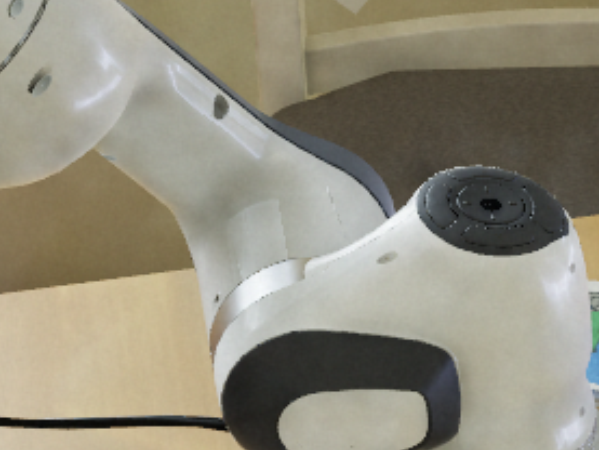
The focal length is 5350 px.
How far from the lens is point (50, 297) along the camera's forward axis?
10.008 ft

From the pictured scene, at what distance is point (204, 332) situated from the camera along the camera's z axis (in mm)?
3016

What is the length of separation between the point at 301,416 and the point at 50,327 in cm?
57.1

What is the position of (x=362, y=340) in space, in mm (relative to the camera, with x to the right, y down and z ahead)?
(29, 53, 2468)

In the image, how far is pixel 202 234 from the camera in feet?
8.401

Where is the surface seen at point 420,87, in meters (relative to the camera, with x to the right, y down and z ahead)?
(0.082, -0.093, 3.611)

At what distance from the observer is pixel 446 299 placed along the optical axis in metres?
2.464

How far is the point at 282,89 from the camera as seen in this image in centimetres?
364.6

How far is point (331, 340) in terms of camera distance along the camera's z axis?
2.467 metres

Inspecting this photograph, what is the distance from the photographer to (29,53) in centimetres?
234.1

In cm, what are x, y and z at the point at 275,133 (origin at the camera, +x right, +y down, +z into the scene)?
(-1.1, -4.4, 256.0)

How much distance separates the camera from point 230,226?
8.348ft

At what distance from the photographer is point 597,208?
3.490 metres
